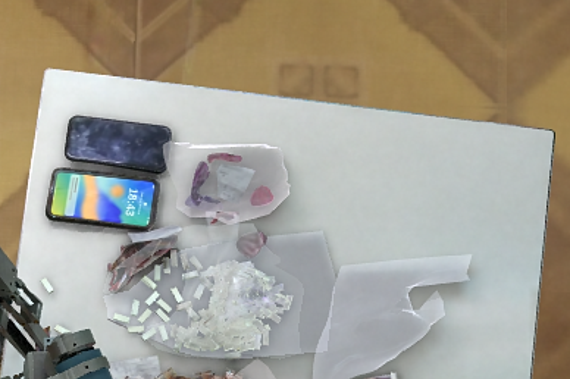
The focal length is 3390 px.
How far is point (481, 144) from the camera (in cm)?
459.2
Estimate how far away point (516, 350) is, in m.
4.497
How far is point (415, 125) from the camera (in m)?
4.602
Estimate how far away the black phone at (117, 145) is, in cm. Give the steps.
True size ≈ 6.7 cm
Edge pixels: (114, 167), (121, 120)
Apparent size = √((121 - 114)² + (167 - 120)²) = 48 px
Distance = focal length × true size / apparent size = 3390 × 6.7 / 48 = 473.2 cm
